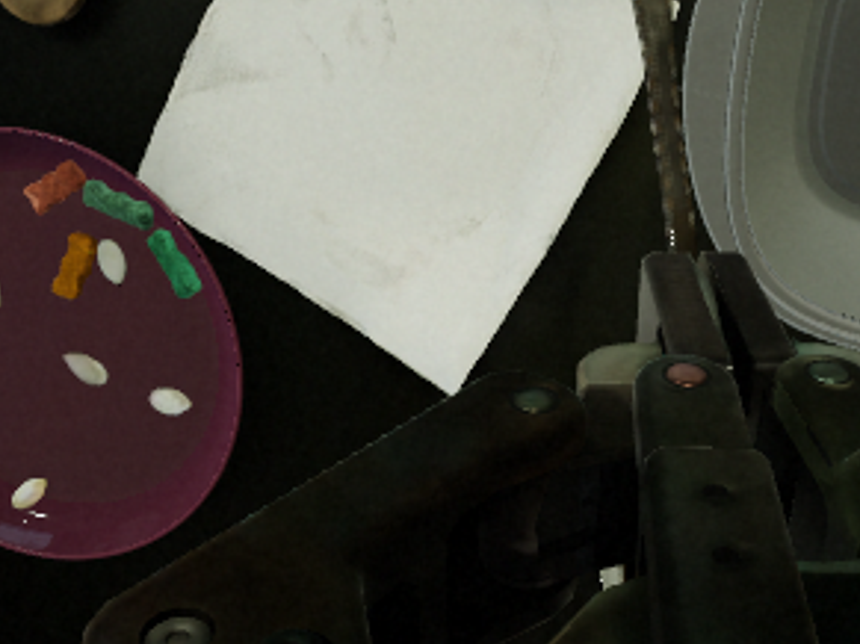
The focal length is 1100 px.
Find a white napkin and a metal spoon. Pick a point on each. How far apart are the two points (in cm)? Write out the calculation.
White napkin: at (382, 122), depth ≈ 42.2 cm
Metal spoon: at (651, 22), depth ≈ 19.4 cm
Offset across the image ≈ 8.7 cm
Depth offset = 42.2 - 19.4 = 22.8 cm
Distance = √(offset across the image² + depth offset²) = √(8.7² + 22.8²) = 24.4 cm
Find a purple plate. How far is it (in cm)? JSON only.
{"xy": [122, 494], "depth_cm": 48.7}
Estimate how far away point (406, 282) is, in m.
0.427
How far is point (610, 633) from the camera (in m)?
0.092
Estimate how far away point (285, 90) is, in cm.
42.5
